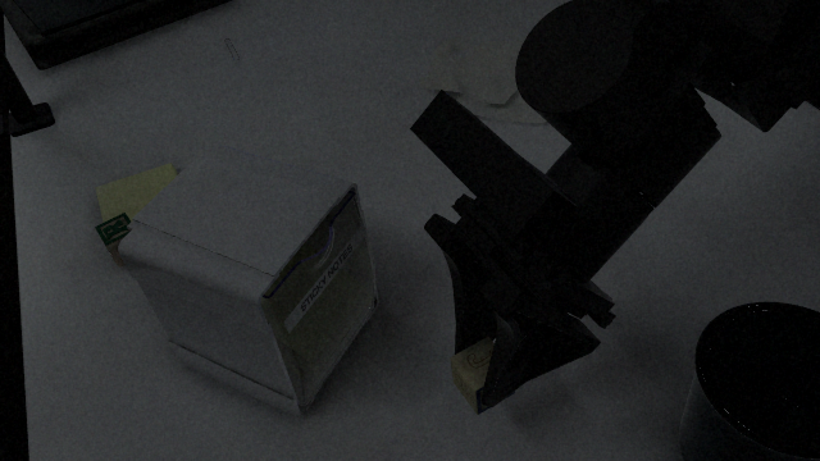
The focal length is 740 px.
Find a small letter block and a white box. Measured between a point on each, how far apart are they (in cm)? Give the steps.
Small letter block: pixel (464, 370), depth ~ 45.0 cm
White box: pixel (213, 309), depth ~ 47.3 cm
Difference in the image plane ~ 16.3 cm
Depth difference = 47.3 - 45.0 = 2.3 cm
Total distance = sqrt(difference in the image plane**2 + depth difference**2) = sqrt(16.3**2 + 2.3**2) = 16.5 cm
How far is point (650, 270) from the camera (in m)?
0.60
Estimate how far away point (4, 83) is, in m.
0.79
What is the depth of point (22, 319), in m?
0.63
